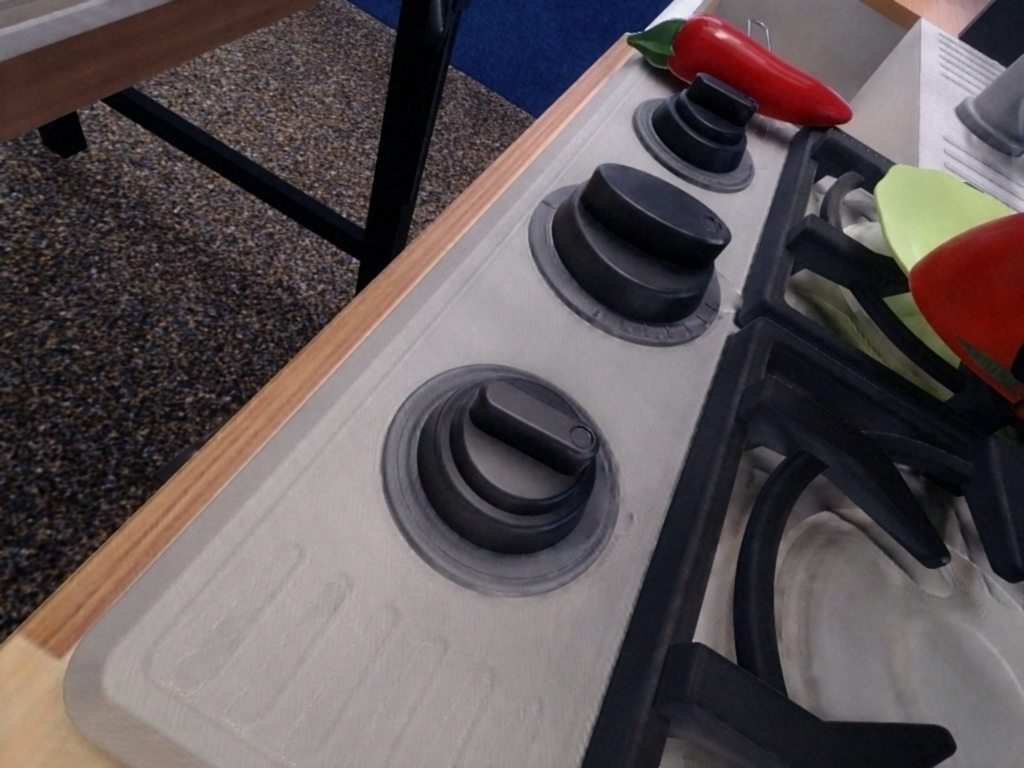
Prompt: Could you tell me the width of the stove knob at pixel 622,258 in inches? Use a full sentence.
Response: A grasp on the stove knob at pixel 622,258 requires a jaw opening of about 1.8 inches.

Prompt: In terms of distance to the camera, which is greater: the red pepper or the stove knob at pixel 622,258? Use a full sentence.
Response: Depth comparison of the red pepper and the stove knob at pixel 622,258: the farther is the red pepper.

